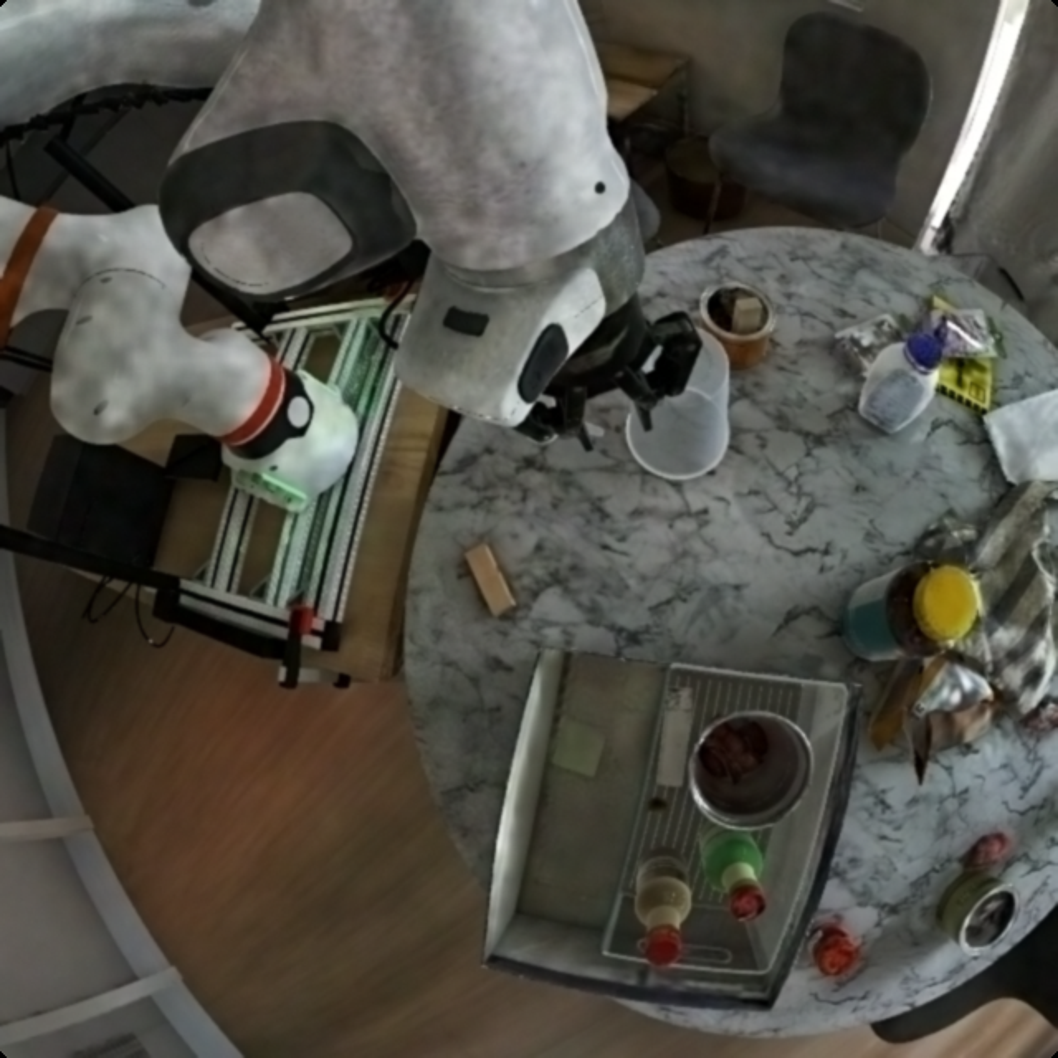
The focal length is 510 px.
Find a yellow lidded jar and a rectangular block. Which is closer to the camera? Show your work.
Yellow lidded jar: pixel (878, 605), depth ≈ 35.2 cm
Rectangular block: pixel (503, 604), depth ≈ 52.4 cm
Compare the depths: 35.2 < 52.4
Answer: yellow lidded jar
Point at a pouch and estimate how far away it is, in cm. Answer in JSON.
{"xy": [962, 333], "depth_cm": 43.7}
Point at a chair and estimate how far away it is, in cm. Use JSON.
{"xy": [799, 154], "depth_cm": 95.6}
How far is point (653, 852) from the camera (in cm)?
41.6
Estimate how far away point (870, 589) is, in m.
0.387
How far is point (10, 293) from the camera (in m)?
0.213
